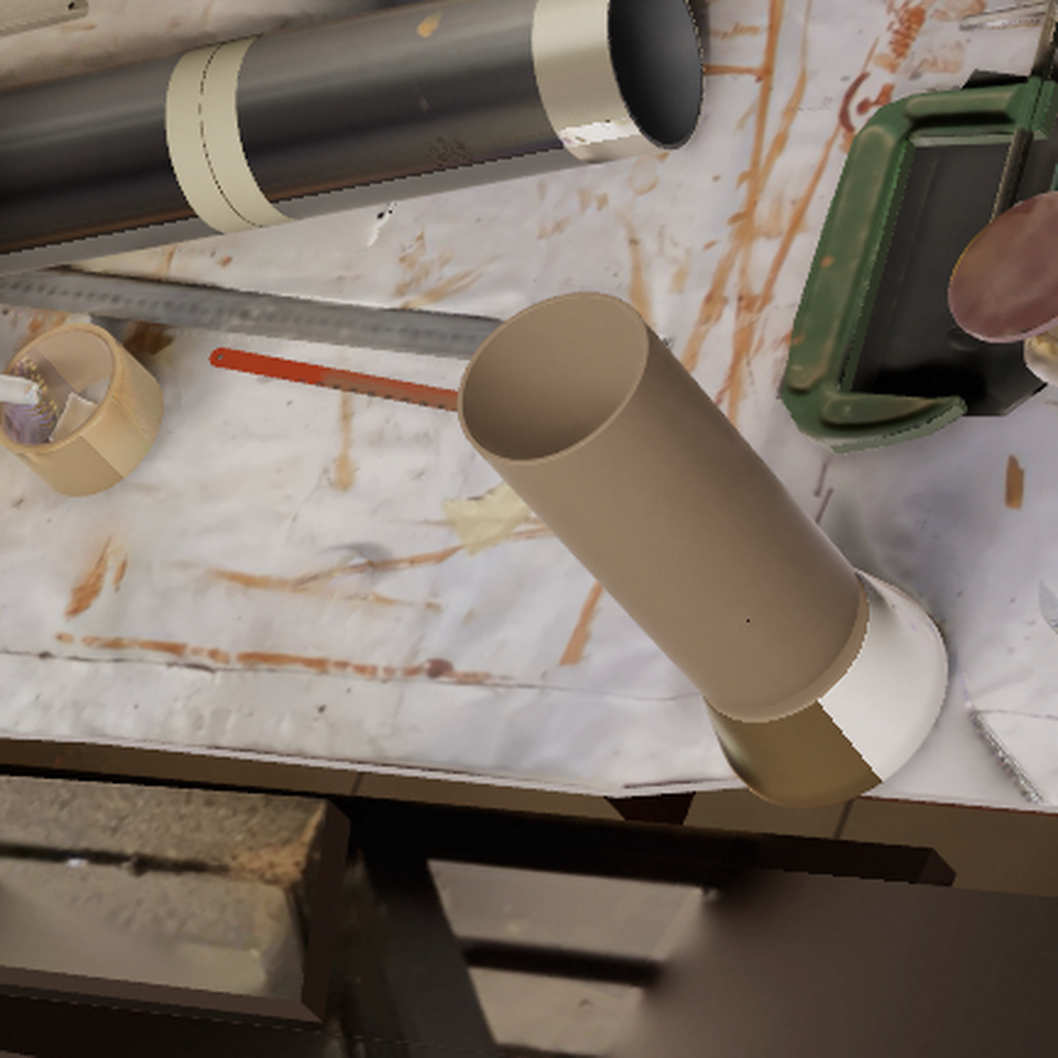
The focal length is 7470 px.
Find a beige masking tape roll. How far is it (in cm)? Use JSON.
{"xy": [69, 346], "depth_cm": 424.7}
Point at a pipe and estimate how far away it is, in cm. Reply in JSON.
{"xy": [780, 696], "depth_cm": 377.1}
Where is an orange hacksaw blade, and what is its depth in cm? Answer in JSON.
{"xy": [238, 363], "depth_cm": 421.4}
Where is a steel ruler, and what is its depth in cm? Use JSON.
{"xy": [199, 300], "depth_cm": 425.8}
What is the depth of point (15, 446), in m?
4.21
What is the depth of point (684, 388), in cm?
364.9
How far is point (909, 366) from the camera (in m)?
3.94
